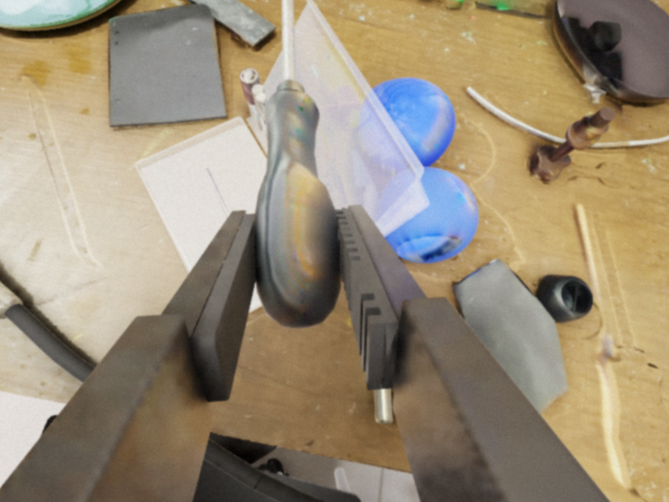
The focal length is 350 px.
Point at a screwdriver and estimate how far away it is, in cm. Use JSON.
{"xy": [304, 215], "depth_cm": 8.0}
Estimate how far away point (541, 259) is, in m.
0.189
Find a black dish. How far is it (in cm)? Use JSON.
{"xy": [649, 74], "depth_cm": 21.6}
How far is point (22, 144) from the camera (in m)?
0.190
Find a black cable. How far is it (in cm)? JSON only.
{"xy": [248, 476], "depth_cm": 15.2}
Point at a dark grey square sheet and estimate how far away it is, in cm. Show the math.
Location: (180, 75)
Opposite edges: (108, 71), (219, 59)
Size in the image = sqrt((219 - 108)**2 + (71 - 59)**2) = 112 px
Real size ~ 6.3 cm
Distance = focal length * real size / size in the image = 350 * 6.3 / 112 = 19.7 cm
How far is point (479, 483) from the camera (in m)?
0.026
